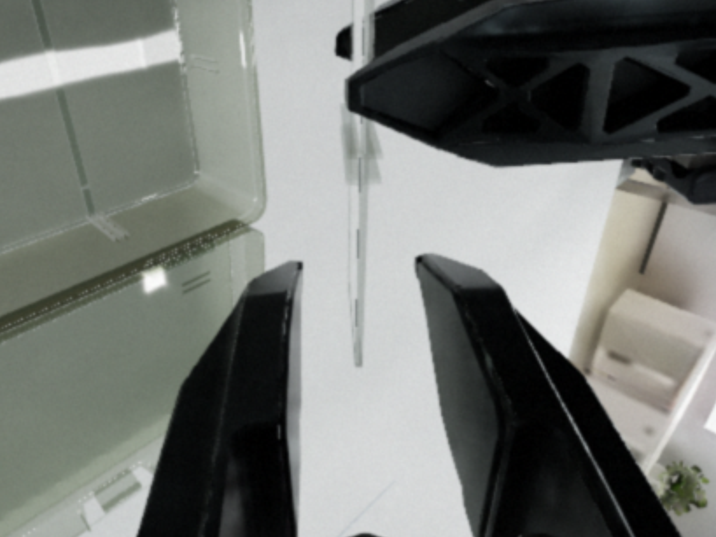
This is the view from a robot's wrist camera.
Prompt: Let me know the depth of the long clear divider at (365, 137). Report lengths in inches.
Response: 4.1 inches.

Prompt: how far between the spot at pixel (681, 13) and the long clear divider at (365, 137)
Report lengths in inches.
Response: 2.2 inches.

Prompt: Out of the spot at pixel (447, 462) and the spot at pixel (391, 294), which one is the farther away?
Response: The spot at pixel (447, 462).

